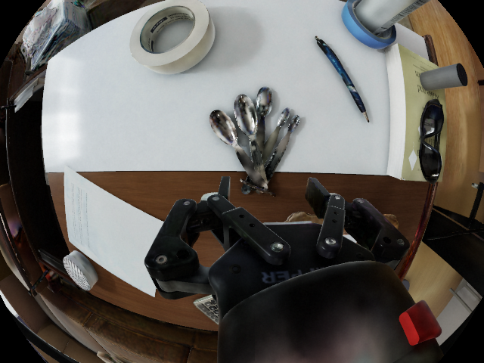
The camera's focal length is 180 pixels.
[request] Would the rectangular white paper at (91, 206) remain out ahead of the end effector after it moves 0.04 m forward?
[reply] Yep.
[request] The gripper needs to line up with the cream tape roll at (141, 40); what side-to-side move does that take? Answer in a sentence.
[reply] For the fingers to line up with the cream tape roll at (141, 40), the hand should shift 15.7 cm left.
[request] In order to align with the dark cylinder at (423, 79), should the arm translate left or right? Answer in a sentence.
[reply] Compared with the jaws, the dark cylinder at (423, 79) is off to the right.
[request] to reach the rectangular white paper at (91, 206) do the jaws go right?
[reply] Nope.
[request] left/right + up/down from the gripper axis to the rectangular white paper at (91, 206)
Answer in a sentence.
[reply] Aligning the claw with the rectangular white paper at (91, 206) in the gripper's own frame takes 32.1 cm left and 8.6 cm down.
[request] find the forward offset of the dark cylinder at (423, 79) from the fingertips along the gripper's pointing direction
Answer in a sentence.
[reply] For the fingertips to be even with the dark cylinder at (423, 79), the arm must advance 3.5 cm.
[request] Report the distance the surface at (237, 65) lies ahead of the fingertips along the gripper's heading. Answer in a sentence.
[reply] The axial distance from the jaws to the surface at (237, 65) is 9.8 cm.
